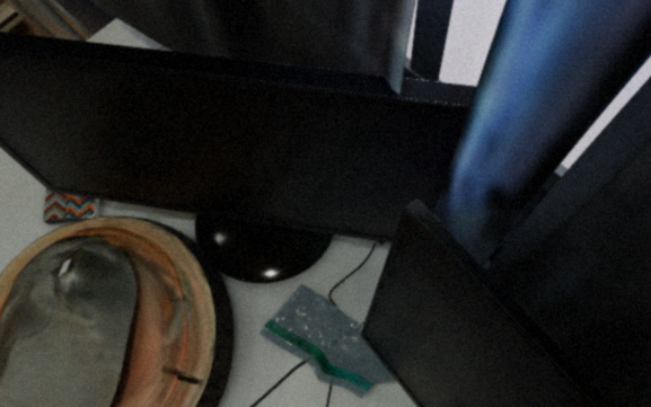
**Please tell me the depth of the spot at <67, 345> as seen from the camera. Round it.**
72 cm.

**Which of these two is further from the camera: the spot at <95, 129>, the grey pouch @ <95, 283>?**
The grey pouch @ <95, 283>.

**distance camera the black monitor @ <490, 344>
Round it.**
45 cm.

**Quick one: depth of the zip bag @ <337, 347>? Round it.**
80 cm.

